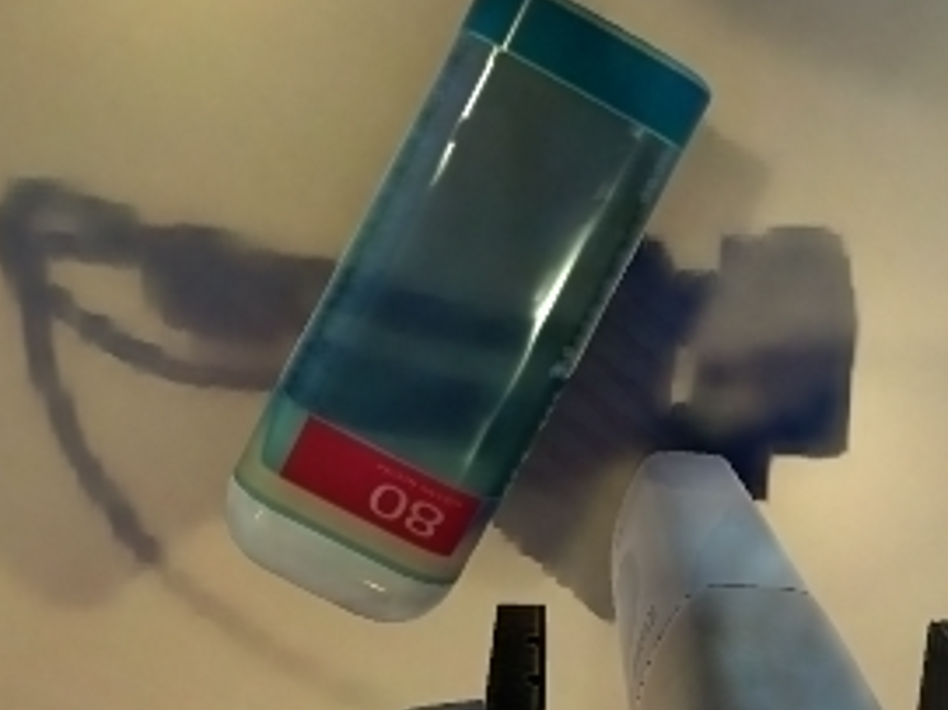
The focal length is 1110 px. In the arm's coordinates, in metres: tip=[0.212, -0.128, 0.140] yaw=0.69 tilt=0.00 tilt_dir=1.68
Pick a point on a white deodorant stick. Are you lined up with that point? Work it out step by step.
White deodorant stick: pixel (694, 533)
Going straight down, the gripper lands at: (678, 525)
Gap right in the picture ≈ -0.004 m
Gap up in the picture ≈ 0.016 m
Picture right, in the arm's axes = (cos(yaw), sin(yaw)) = (cos(0.69), sin(0.69)) = (0.771, 0.637)
Picture up, in the arm's axes = (-sin(yaw), cos(yaw)) = (-0.637, 0.771)
Move = gap right × picture right + gap up × picture up = -0.004 × (0.771, 0.637) + 0.016 × (-0.637, 0.771) = (-0.013, 0.010) m
Target = tip + move = (0.212, -0.128) + (-0.013, 0.010) = (0.199, -0.118) m
Length of the move = √((-0.013)² + 0.010²) = 0.016 m
Lined up (within 0.02 m)? 0.016 < 0.02, so yes
